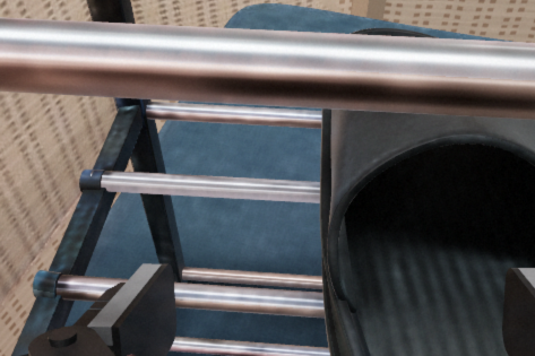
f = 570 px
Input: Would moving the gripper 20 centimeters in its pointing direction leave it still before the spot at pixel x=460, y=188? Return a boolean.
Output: false
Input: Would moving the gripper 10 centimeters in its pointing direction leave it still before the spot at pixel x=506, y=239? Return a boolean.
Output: false
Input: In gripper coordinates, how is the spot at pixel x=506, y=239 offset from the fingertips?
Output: right 0.068 meters; down 0.011 meters; forward 0.079 meters
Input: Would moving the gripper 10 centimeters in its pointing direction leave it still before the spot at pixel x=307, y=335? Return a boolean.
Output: true
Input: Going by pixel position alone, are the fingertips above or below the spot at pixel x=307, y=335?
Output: above
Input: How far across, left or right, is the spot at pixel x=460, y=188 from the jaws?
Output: right 0.054 meters
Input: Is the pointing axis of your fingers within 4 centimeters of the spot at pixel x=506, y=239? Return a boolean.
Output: false
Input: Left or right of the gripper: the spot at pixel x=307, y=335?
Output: left
